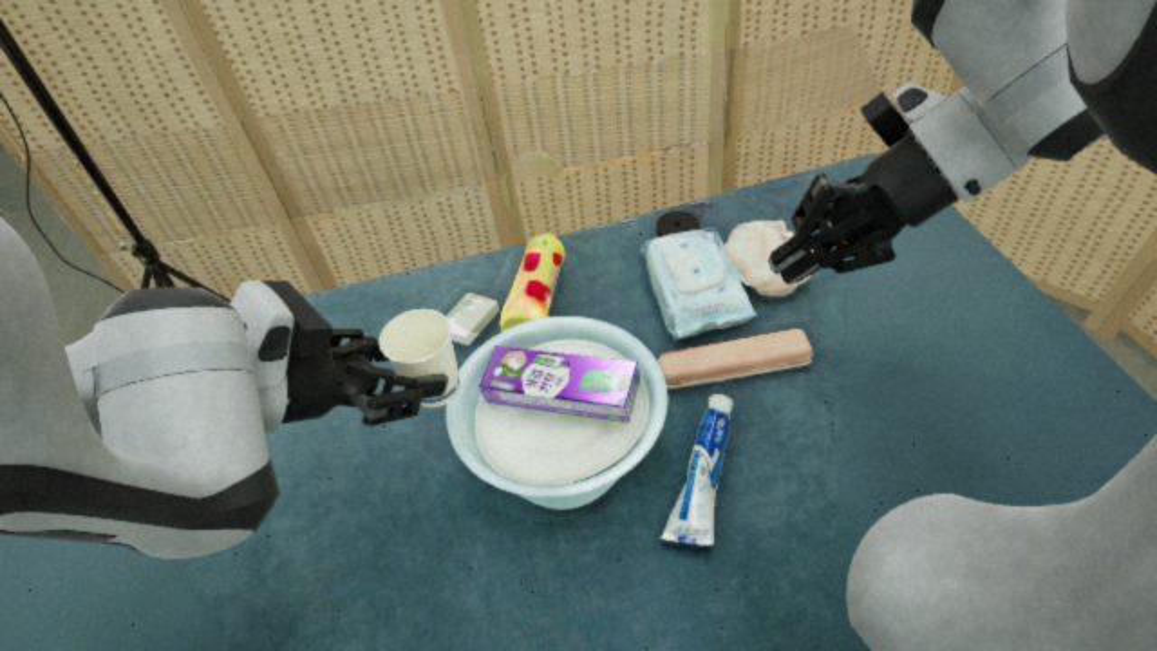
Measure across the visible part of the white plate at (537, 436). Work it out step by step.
True size ≈ 19.3 cm
Opposite edges: (477, 444), (645, 425)
Size in pixels = √((645 - 477)² + (444 - 425)²) = 169 px
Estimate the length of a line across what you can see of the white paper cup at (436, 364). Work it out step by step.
True size ≈ 10.1 cm
Opposite edges: (399, 314), (457, 392)
Size in pixels = √((457 - 399)² + (392 - 314)²) = 97 px
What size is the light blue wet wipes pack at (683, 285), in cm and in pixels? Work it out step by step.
True size ≈ 11.8 cm
Opposite edges: (654, 296), (733, 268)
Size in pixels = √((733 - 654)² + (296 - 268)²) = 84 px
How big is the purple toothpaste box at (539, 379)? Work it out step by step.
True size ≈ 17.9 cm
Opposite edges: (484, 373), (636, 392)
Size in pixels = √((636 - 484)² + (392 - 373)²) = 153 px
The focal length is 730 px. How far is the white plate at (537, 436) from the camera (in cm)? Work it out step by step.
Depth = focal length × true size / size in pixels = 730 × 19.3 / 169 = 83.4 cm
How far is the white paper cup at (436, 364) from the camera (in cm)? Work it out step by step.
Depth = focal length × true size / size in pixels = 730 × 10.1 / 97 = 76.0 cm
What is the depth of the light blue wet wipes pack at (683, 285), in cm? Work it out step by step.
Depth = focal length × true size / size in pixels = 730 × 11.8 / 84 = 102.5 cm
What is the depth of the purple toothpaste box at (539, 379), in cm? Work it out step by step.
Depth = focal length × true size / size in pixels = 730 × 17.9 / 153 = 85.4 cm
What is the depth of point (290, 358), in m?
0.623
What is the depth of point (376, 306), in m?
1.102
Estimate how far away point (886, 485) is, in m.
0.823
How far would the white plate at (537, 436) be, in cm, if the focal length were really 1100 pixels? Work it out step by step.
Depth = focal length × true size / size in pixels = 1100 × 19.3 / 169 = 125.6 cm
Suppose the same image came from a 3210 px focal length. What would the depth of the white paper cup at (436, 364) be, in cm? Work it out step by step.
Depth = focal length × true size / size in pixels = 3210 × 10.1 / 97 = 334.2 cm
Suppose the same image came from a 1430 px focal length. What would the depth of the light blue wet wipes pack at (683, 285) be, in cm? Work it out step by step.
Depth = focal length × true size / size in pixels = 1430 × 11.8 / 84 = 200.9 cm
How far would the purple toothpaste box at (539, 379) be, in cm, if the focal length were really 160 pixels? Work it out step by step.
Depth = focal length × true size / size in pixels = 160 × 17.9 / 153 = 18.7 cm
